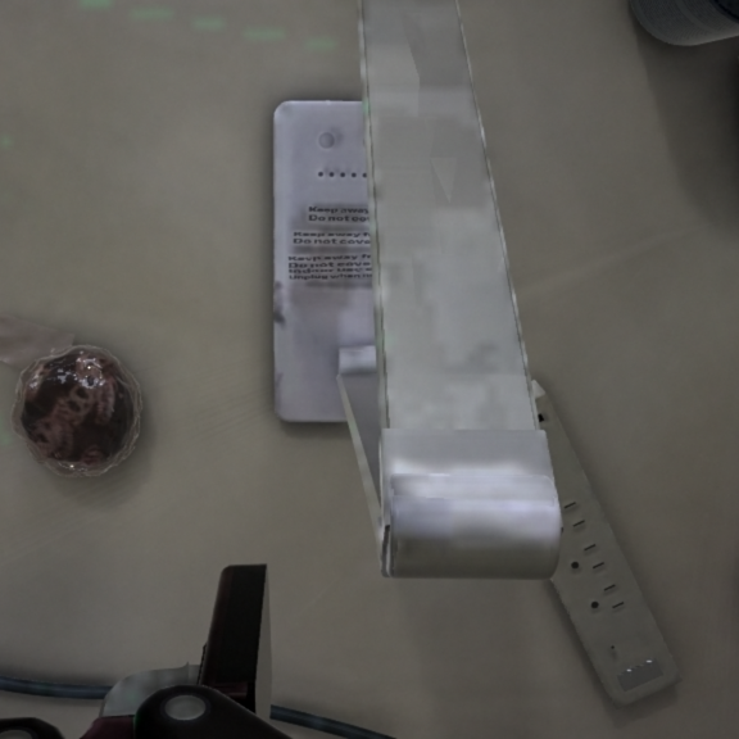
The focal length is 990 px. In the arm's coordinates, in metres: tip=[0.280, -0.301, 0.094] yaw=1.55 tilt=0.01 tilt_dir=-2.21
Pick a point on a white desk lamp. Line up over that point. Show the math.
White desk lamp: pixel (429, 353)
Where the gripper would land: (498, 530)
Gap right in the image ≈ -0.010 m
Gap up in the image ≈ 0.025 m
Image right, in the arm's axes = (cos(yaw), sin(yaw)) = (cos(1.55), sin(1.55)) = (0.021, 1.000)
Image up, in the arm's axes = (-sin(yaw), cos(yaw)) = (-1.000, 0.021)
Move = gap right × image right + gap up × image up = -0.010 × (0.021, 1.000) + 0.025 × (-1.000, 0.021) = (-0.025, -0.009) m
Target = tip + move = (0.280, -0.301) + (-0.025, -0.009) = (0.255, -0.310) m
Length of the move = √((-0.025)² + (-0.009)²) = 0.027 m
Already lined up (within 0.02 m)? 0.027 ≥ 0.02, so no
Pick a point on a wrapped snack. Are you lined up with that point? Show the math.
Wrapped snack: pixel (59, 420)
Where the gripper would land: (498, 530)
Gap right in the image ≈ -0.177 m
Gap up in the image ≈ -0.081 m, ignoring height (the point only appears above the landing spot because of the viewpoint)
Image right, in the arm's axes = (cos(yaw), sin(yaw)) = (cos(1.55), sin(1.55)) = (0.021, 1.000)
Image up, in the arm's axes = (-sin(yaw), cos(yaw)) = (-1.000, 0.021)
Move = gap right × image right + gap up × image up = -0.177 × (0.021, 1.000) + (-0.081) × (-1.000, 0.021) = (0.077, -0.179) m
Target = tip + move = (0.280, -0.301) + (0.077, -0.179) = (0.357, -0.480) m
Length of the move = √(0.077² + (-0.179)²) = 0.195 m
Lined up (within 0.02 m)? 0.195 ≥ 0.02, so no
